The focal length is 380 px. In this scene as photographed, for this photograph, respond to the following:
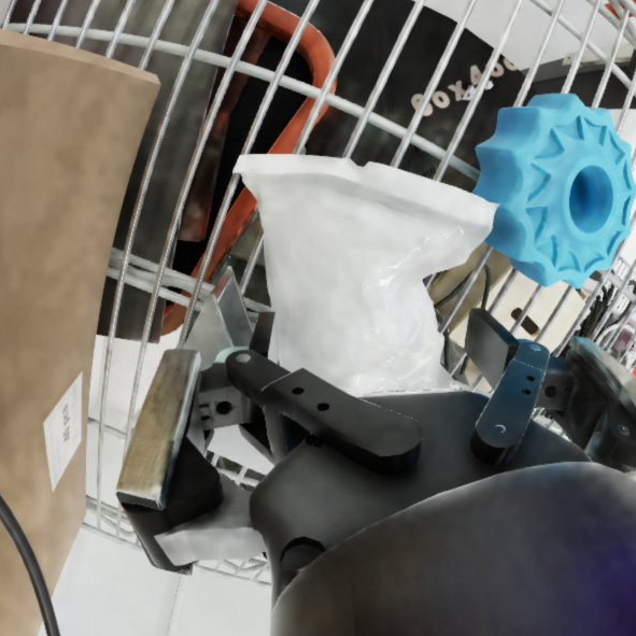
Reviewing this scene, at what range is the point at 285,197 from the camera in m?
0.147

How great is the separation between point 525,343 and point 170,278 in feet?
0.557

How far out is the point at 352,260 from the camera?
5.31 inches

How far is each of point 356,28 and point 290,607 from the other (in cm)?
18.2

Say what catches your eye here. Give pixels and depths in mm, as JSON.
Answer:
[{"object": "blue scalloped ring", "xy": [547, 192], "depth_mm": 117}]

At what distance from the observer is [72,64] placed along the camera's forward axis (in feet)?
0.233

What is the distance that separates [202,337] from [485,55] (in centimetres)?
47.5

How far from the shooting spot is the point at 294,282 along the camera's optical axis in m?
0.153

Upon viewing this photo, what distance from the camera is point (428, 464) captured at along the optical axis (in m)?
0.075

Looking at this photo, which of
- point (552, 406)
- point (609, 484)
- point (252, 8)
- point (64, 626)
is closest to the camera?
point (609, 484)

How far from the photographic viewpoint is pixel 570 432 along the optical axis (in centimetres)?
10.7

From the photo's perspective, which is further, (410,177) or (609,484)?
(410,177)

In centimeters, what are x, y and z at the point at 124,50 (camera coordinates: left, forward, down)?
(13.1, 19.0, -18.9)

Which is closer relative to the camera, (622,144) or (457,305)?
(622,144)

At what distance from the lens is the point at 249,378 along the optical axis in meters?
0.104

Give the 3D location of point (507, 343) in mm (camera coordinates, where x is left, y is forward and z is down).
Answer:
(-69, 126, 9)

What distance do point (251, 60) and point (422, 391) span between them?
28.1cm

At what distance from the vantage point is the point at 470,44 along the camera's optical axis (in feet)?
1.162
